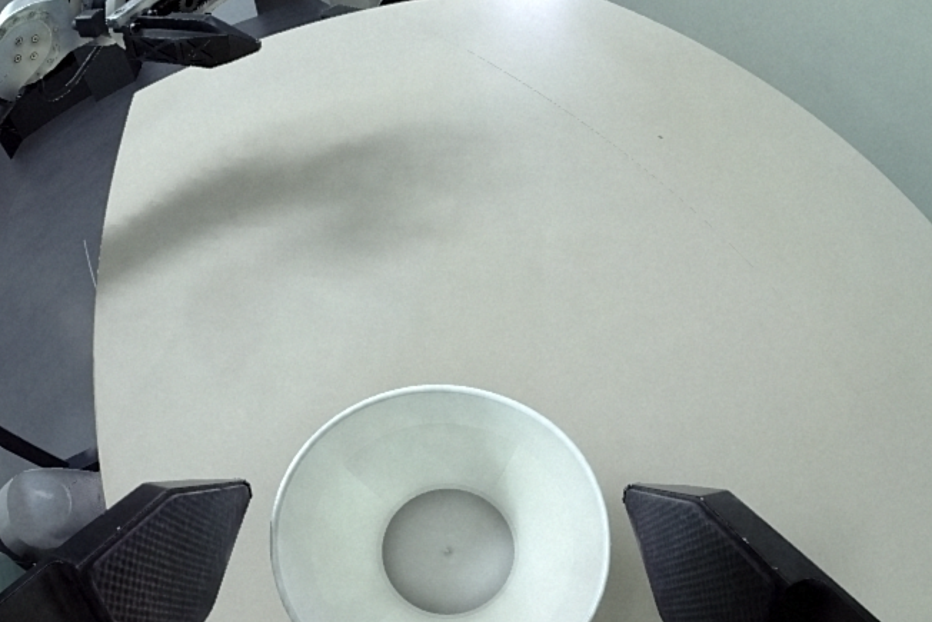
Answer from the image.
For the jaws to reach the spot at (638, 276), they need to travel eleven centimetres right, five centimetres up and fourteen centimetres forward.
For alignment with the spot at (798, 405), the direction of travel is right.
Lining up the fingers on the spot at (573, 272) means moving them seven centimetres right and five centimetres up.
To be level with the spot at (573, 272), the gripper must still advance fourteen centimetres.
